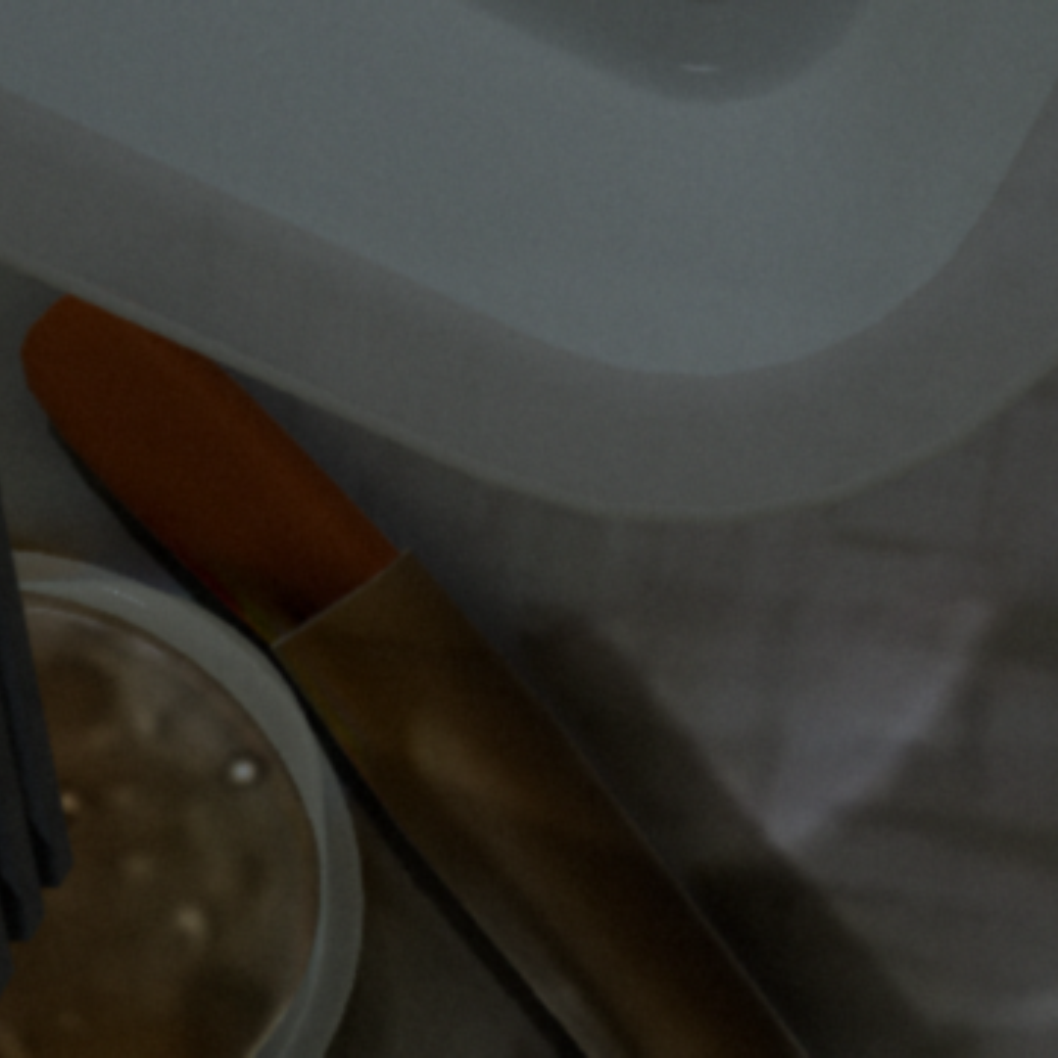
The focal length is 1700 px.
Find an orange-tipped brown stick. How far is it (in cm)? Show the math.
Position in the image: (545, 839)
Endpoints: (345, 752), (483, 635)
Size in pixels = √((483 − 345)² + (752 − 635)²) = 181 px
Actual size ≈ 1.6 cm
Depth = focal length × actual size / size in pixels = 1700 × 1.6 / 181 = 15.0 cm
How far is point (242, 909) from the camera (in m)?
0.140
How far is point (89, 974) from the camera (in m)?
0.141
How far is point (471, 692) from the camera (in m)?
0.147
